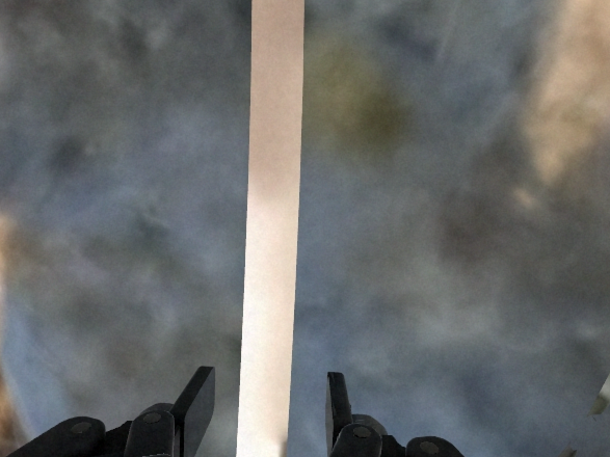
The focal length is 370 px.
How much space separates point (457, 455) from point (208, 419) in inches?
3.68

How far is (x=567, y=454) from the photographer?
17.7 cm

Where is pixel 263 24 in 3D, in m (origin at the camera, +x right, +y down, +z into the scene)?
(-0.018, -0.085, 0.154)

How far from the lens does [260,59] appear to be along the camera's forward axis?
0.506 feet

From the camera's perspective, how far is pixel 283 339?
159 mm

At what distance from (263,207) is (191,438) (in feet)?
0.293

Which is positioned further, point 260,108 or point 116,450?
point 260,108

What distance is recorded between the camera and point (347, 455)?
0.099 meters

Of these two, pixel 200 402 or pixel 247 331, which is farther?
pixel 247 331

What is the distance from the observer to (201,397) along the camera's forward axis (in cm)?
13.4

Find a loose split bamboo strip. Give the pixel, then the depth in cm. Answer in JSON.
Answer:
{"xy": [273, 295], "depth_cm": 15.8}

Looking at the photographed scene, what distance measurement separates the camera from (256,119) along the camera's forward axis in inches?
6.11

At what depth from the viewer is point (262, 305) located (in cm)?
15.8

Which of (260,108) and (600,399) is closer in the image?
(260,108)

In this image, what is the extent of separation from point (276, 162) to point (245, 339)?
0.253 ft

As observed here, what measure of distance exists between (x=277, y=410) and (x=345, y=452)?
2.65 inches

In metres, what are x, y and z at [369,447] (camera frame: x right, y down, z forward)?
(0.018, 0.061, 0.103)

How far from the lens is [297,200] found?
158 mm
